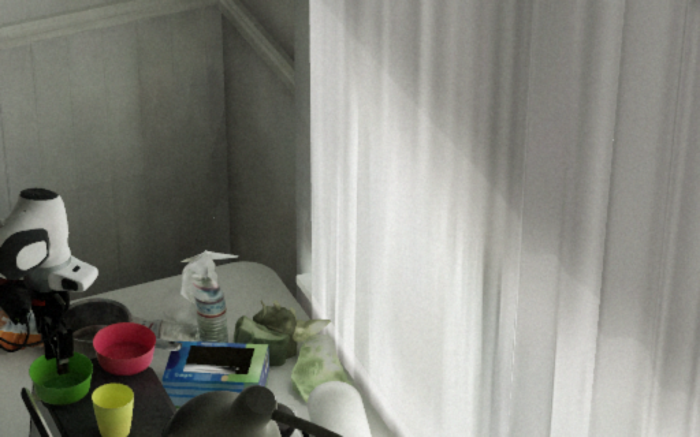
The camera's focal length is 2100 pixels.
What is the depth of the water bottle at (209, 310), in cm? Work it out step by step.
True size: about 6.2 cm
Opposite edges: (197, 313), (226, 308)
Size in pixels = sqrt((226 - 197)^2 + (313 - 308)^2) = 29 px
Depth = focal length * true size / size in pixels = 2100 * 6.2 / 29 = 449.0 cm
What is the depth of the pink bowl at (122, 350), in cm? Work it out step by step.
True size: about 11.4 cm
Opposite edges: (94, 348), (154, 348)
Size in pixels = 154 - 94 = 60 px
Depth = focal length * true size / size in pixels = 2100 * 11.4 / 60 = 399.0 cm
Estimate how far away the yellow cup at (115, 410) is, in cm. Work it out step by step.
True size: about 6.8 cm
Opposite edges: (94, 410), (132, 410)
Size in pixels = 132 - 94 = 38 px
Depth = focal length * true size / size in pixels = 2100 * 6.8 / 38 = 375.8 cm
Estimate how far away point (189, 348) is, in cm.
426.7
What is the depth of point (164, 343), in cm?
423.6
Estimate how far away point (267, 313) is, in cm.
433.9
